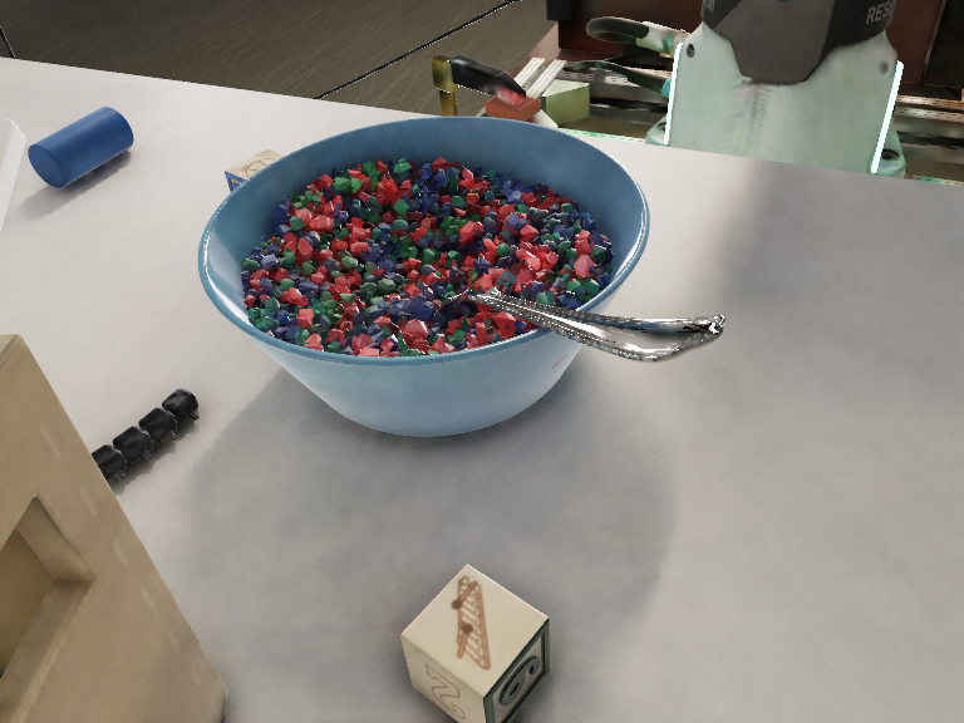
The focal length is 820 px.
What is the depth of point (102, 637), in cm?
18.0
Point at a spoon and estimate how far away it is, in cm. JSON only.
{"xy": [616, 330], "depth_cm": 23.5}
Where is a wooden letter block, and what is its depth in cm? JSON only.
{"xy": [475, 665], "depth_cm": 21.8}
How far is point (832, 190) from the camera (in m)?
0.439
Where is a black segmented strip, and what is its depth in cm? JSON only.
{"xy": [186, 401], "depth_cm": 33.5}
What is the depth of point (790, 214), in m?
0.425
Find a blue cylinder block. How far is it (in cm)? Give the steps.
Location: (97, 134)
Endpoints: (36, 172), (126, 120)
Apparent size = √((126 - 36)² + (172 - 120)²) = 104 px
Real size ≈ 6.3 cm
Depth = focal length × real size / apparent size = 820 × 6.3 / 104 = 49.7 cm
